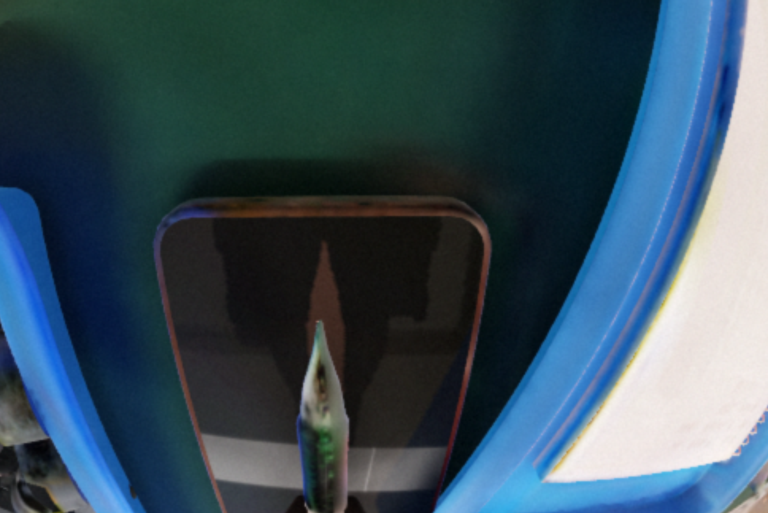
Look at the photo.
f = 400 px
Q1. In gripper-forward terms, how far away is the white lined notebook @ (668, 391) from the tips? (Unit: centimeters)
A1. 0.9 cm.

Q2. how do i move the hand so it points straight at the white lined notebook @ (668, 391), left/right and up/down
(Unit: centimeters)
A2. Right 11.1 cm, then up 1.8 cm.

